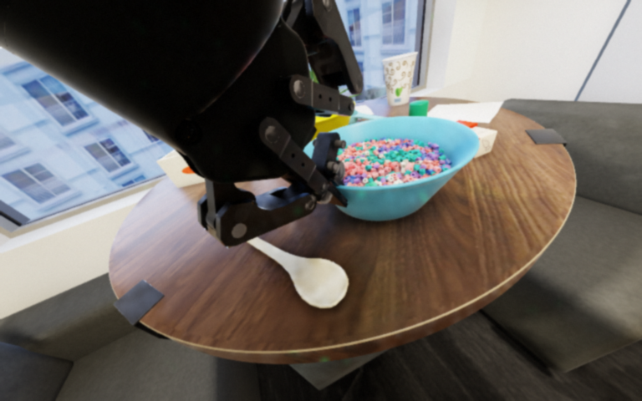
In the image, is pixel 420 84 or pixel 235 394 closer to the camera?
pixel 235 394

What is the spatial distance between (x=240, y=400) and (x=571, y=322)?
1080mm

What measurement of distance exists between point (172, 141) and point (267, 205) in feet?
0.17

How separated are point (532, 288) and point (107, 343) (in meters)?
1.54

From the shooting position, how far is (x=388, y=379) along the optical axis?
780 millimetres

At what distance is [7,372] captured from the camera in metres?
0.55

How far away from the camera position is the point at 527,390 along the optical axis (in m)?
0.68

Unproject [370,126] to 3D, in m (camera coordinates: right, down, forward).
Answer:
(0.072, -0.107, 0.271)

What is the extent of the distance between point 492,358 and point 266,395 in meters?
0.96

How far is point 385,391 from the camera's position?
2.478 ft

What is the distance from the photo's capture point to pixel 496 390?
2.287 ft

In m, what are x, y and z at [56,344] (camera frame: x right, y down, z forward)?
(-0.897, 0.489, 0.636)

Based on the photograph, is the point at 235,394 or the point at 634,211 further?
the point at 634,211

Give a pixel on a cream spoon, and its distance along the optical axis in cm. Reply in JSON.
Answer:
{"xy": [330, 278], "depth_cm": 15.8}

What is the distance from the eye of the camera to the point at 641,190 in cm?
65.1

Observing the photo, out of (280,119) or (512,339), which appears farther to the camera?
(512,339)

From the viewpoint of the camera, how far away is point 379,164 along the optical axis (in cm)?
19.8

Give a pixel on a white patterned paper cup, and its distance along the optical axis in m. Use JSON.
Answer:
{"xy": [398, 86], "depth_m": 0.508}

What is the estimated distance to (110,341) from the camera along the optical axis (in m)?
0.72
